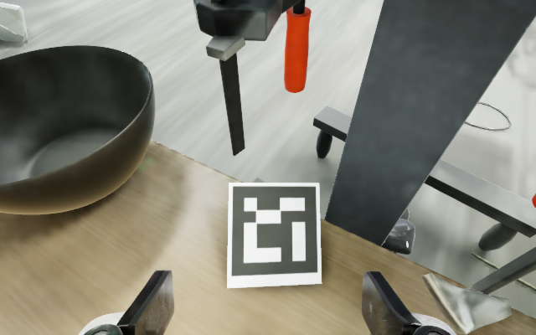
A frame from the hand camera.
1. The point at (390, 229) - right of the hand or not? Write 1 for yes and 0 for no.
1
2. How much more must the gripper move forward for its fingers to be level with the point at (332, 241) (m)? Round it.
0.08 m
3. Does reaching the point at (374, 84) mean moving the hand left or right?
right
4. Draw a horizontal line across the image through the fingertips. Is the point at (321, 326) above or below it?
below
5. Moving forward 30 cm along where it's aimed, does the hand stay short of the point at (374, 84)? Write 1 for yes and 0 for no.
0
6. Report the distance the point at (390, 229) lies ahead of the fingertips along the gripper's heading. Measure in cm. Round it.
26 cm
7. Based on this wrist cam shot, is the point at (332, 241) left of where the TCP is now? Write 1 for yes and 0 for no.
0
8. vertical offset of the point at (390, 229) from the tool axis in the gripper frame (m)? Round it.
down 0.08 m
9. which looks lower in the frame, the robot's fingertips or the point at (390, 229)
the robot's fingertips
